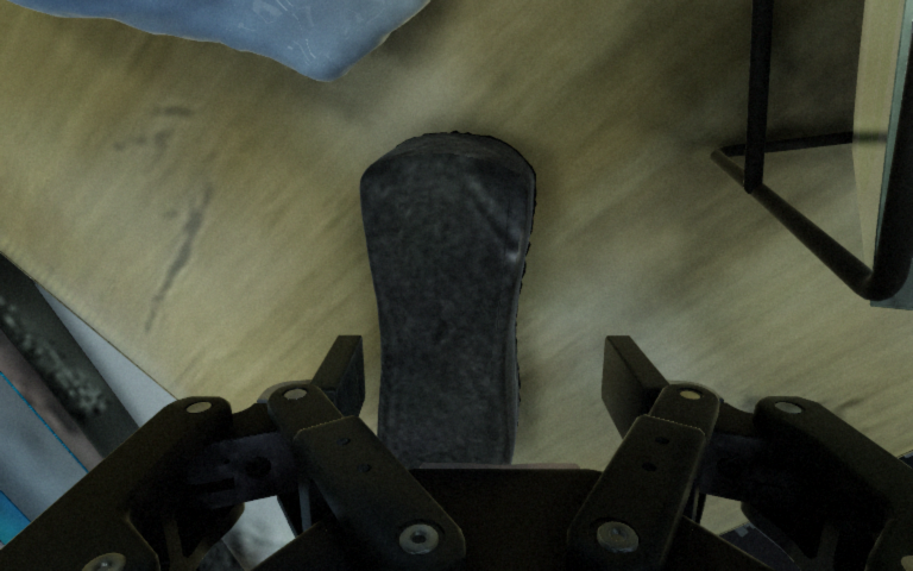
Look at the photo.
From the wrist cam's point of view, where is the surface at (144, 292) relative to the gripper's aim, horizontally and vertically, in cm? Round it. Just the number. Count right and up as positive.
(-14, +1)
Is the gripper going to be short of the surface at (604, 94) even after moving 3 cm in the direction it points?
Nope.
Tell me whether the surface at (304, 142) is left or right of the end effector.
left
Going by the picture from the wrist, should the gripper shift up or shift down to point at the surface at (604, 94)?
up
lateral delta fingertips to the surface at (604, 94)
Report lengths in cm. Round it. Just the number. Positive means right.
+4
Based on the wrist camera, what up or down move of the end effector aligns it with the surface at (304, 142), in cm? Round it. Just the number. Use signs: + is up.
+7
Along the gripper's pointing direction, would the surface at (144, 292) lie beyond a 9 cm advance?
Nope.
After a 2.1 cm push forward along its pointing axis, is the end effector still shy of the surface at (304, 142)?
Yep.
